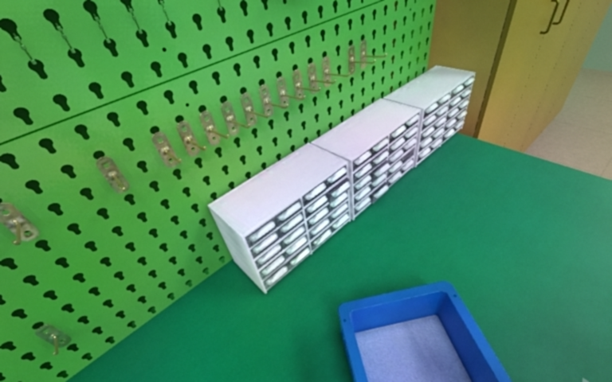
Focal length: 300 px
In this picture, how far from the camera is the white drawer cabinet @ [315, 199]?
The z-distance from the camera to the white drawer cabinet @ [315, 199] is 733mm.
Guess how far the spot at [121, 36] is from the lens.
The camera sees the spot at [121, 36] at a depth of 467mm.
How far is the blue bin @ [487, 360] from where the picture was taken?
Along the camera's viewing axis, the blue bin @ [487, 360] is 499mm out.
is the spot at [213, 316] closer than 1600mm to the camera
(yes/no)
Yes.
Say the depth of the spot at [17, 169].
The spot at [17, 169] lies at roughly 449mm from the camera.
